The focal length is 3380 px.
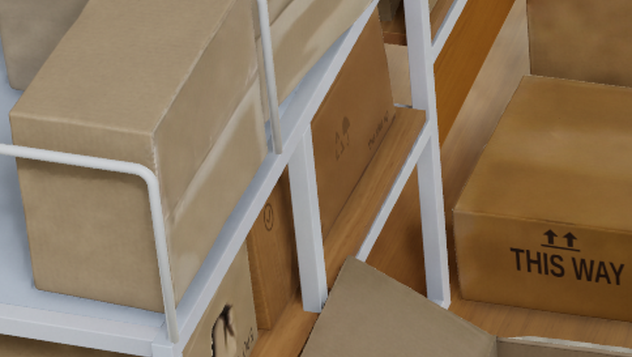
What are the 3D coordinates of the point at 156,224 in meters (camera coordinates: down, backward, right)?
(0.048, -3.511, -0.166)

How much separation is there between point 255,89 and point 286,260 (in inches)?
14.35

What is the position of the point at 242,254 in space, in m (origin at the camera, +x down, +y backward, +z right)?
(0.089, -3.961, -0.087)

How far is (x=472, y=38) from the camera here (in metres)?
4.609

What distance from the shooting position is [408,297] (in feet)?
13.621

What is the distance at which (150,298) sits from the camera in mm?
3626

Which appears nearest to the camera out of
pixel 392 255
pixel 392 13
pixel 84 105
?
pixel 84 105

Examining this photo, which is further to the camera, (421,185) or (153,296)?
(421,185)

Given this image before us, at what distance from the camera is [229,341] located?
155.84 inches

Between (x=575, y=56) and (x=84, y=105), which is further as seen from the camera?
(x=575, y=56)

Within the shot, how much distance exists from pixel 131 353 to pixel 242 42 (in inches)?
14.54

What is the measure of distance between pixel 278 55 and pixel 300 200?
19.7cm

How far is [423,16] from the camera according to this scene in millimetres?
4337

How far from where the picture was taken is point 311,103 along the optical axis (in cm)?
394.5

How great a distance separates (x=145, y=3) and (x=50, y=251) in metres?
0.293

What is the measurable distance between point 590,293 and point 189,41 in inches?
43.86

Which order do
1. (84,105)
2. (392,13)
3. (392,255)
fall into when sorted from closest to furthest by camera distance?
1. (84,105)
2. (392,13)
3. (392,255)

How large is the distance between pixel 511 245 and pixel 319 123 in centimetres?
51.4

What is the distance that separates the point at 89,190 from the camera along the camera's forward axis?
3.565 meters

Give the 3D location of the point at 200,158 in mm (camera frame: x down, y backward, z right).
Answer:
(-21, -3640, -125)

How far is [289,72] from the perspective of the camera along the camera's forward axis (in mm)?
3931

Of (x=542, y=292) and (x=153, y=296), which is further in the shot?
(x=542, y=292)

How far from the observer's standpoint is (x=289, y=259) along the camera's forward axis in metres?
4.095
